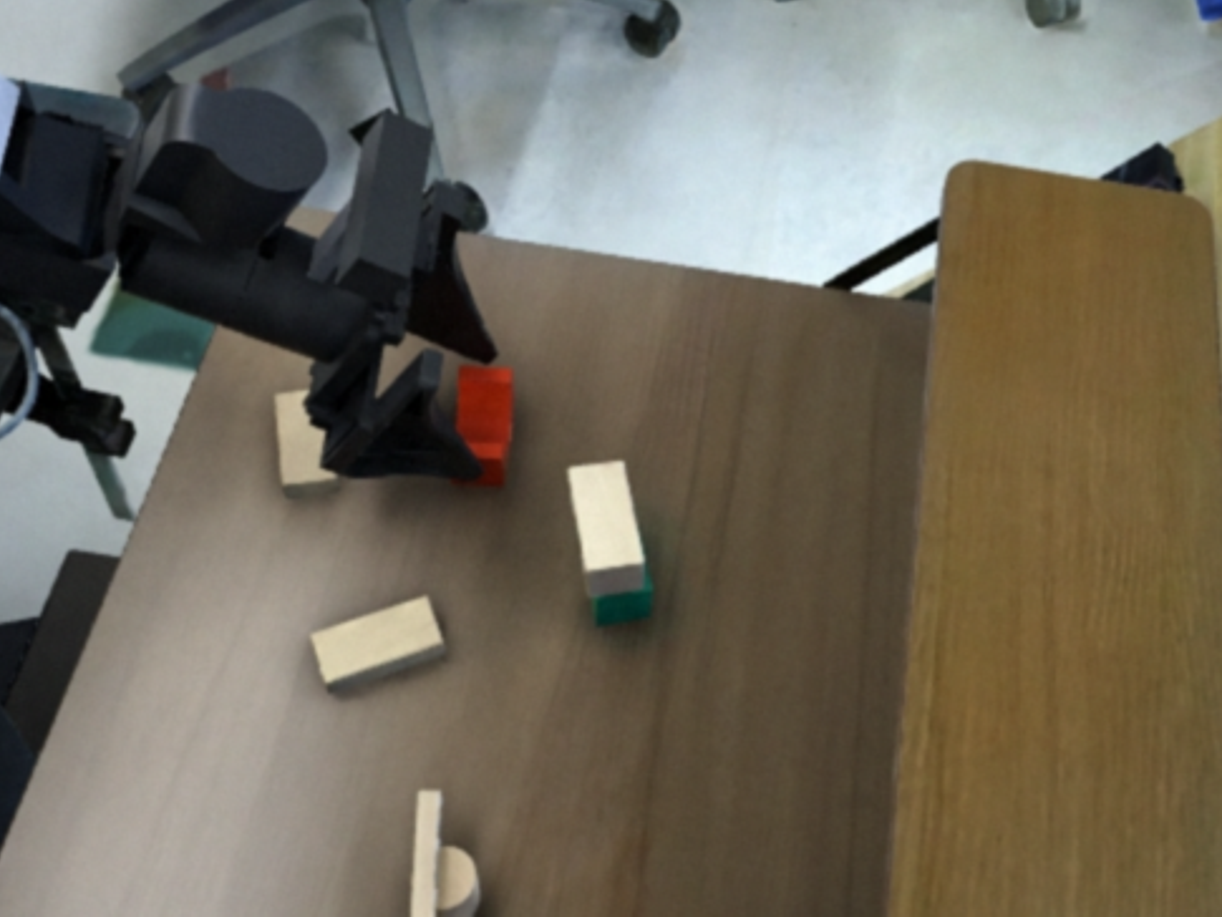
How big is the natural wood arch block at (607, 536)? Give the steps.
Real size ≈ 6.7 cm
Opposite edges: (595, 463), (618, 594)
Size in the image = √((618 - 595)² + (594 - 463)²) = 133 px
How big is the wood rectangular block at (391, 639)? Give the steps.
Real size ≈ 6.0 cm
Opposite edges: (320, 664), (437, 624)
Size in the image = √((437 - 320)² + (664 - 624)²) = 124 px
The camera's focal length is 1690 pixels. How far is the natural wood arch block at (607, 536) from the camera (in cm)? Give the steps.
Distance = focal length · real size / size in the image = 1690 · 6.7 / 133 = 85.1 cm
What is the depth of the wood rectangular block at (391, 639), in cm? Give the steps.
Distance = focal length · real size / size in the image = 1690 · 6.0 / 124 = 81.8 cm
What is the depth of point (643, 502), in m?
0.93
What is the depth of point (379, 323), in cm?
80.8
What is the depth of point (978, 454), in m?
0.81
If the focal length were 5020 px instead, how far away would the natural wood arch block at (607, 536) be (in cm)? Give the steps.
Distance = focal length · real size / size in the image = 5020 · 6.7 / 133 = 252.9 cm
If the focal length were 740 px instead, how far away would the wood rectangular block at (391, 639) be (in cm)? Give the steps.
Distance = focal length · real size / size in the image = 740 · 6.0 / 124 = 35.8 cm
